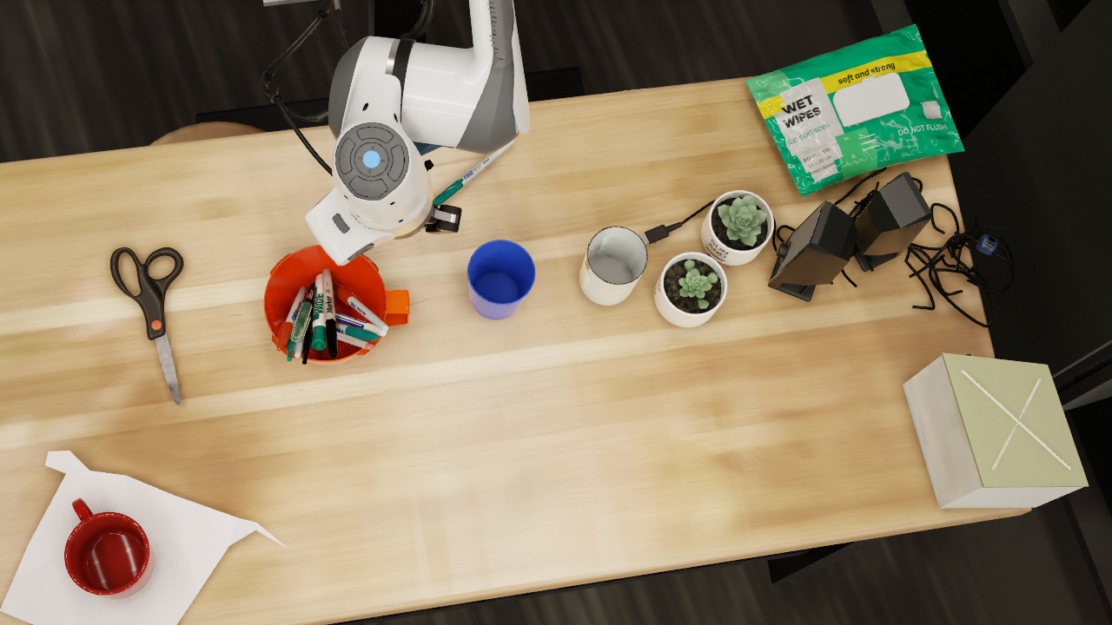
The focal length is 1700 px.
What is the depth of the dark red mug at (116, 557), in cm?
188.7
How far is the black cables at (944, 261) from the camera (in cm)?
202.8
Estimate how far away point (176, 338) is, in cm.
195.2
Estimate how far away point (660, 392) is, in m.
1.995
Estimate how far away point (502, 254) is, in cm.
196.1
